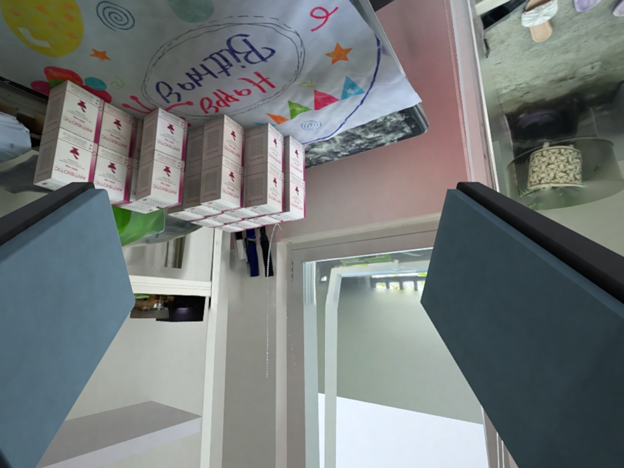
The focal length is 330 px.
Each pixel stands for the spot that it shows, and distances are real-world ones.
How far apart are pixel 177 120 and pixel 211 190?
0.576 ft

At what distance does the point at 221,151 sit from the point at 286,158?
16.2cm

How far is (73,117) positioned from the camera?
21.58 inches

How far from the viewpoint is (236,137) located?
0.702 meters

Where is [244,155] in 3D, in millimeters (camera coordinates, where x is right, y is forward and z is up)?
(-155, 720, 176)

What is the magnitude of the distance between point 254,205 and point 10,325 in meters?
0.656

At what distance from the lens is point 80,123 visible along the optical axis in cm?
56.0

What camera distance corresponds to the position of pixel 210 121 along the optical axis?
0.688 m

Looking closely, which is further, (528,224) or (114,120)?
(114,120)

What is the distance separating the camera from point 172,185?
63.9cm

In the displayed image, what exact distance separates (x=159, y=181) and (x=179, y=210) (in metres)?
0.105

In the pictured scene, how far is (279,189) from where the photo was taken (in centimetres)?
72.7

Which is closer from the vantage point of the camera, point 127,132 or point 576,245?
point 576,245

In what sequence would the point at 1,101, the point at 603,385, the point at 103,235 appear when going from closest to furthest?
the point at 603,385 → the point at 103,235 → the point at 1,101

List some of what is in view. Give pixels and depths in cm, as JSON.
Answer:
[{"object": "box", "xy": [165, 137], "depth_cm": 64.1}]

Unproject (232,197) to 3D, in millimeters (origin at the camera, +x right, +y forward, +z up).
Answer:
(-169, 664, 76)

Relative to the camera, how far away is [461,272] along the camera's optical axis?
6.3 cm

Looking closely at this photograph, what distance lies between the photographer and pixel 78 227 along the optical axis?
0.170ft
